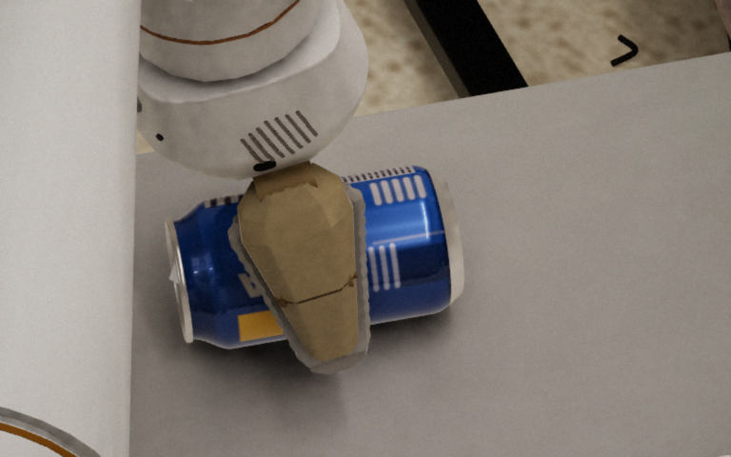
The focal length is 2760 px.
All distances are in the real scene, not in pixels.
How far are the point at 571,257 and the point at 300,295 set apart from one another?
16.8 cm

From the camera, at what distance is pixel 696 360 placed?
120.9 centimetres

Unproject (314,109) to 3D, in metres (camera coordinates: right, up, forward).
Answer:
(-0.020, 0.046, 1.078)

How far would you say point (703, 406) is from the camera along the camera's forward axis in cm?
119.4

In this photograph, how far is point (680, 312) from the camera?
4.020ft

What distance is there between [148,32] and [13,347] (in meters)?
0.254

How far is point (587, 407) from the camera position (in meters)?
1.195

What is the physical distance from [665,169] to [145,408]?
26.8 cm

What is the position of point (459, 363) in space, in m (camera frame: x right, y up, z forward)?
(0.041, -0.059, 1.210)

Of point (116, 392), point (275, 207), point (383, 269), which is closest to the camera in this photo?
point (116, 392)

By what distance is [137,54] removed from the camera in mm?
930

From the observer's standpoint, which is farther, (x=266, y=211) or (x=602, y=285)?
(x=602, y=285)

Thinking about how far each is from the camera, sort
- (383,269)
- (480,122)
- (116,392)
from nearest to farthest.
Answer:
(116,392), (383,269), (480,122)

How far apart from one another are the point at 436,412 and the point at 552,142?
162mm

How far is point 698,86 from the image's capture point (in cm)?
130.7

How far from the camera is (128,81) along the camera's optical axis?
2.988 feet

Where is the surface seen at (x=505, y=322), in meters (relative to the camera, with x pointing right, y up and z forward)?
(0.062, -0.041, 1.223)

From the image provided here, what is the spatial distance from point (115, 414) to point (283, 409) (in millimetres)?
367

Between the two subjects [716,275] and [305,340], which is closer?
[305,340]

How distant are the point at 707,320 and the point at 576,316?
5.8 centimetres

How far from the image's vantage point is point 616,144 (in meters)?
1.286

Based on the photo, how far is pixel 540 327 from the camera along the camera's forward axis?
1221 millimetres

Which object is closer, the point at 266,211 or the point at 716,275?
the point at 266,211
